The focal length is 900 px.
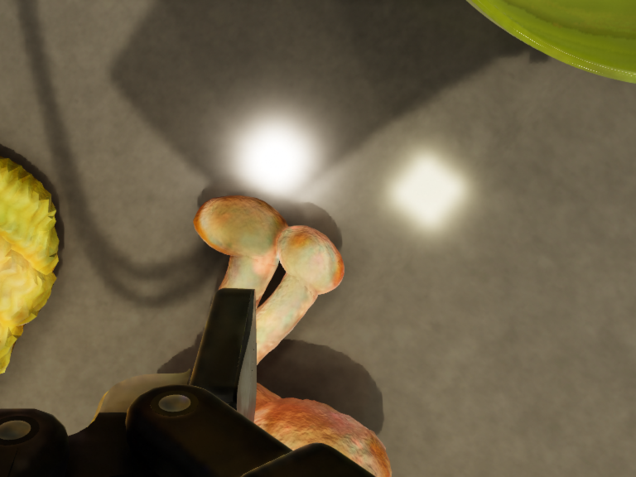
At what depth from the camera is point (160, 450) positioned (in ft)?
0.34

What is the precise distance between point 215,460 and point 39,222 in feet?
0.84

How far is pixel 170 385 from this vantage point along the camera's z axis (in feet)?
0.38

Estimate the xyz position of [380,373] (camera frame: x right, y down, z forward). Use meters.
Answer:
(0.026, 0.056, 0.378)

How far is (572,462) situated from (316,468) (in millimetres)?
329

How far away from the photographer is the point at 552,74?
0.35 m

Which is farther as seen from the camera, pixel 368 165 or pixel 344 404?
pixel 344 404

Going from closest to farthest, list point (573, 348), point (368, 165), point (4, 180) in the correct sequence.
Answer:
point (4, 180) → point (368, 165) → point (573, 348)

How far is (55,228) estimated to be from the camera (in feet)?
1.13

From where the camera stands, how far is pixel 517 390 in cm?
38.2

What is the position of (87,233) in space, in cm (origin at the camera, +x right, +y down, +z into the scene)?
(-9.1, -0.2, 35.6)

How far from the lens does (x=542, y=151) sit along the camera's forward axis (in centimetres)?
35.4

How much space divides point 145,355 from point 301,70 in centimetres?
13.2

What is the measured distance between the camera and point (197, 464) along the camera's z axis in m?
0.10

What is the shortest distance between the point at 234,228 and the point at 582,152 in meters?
0.14

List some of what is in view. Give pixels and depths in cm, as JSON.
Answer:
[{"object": "pink plush animal", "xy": [249, 233], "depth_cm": 32.9}]

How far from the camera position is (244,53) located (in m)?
0.34
